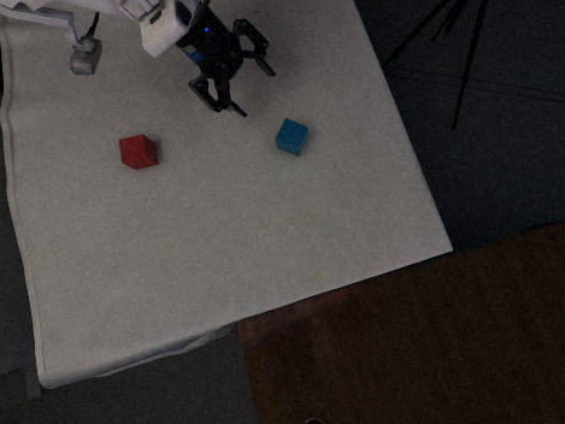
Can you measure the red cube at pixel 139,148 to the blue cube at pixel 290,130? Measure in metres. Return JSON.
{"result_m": 0.296}
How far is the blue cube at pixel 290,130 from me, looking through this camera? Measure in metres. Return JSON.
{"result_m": 0.617}
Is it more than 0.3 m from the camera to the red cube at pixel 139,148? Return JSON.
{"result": true}
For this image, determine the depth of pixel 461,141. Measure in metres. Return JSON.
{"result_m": 1.376}
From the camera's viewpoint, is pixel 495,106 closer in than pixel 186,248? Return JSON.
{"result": false}
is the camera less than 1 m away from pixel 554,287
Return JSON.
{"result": true}
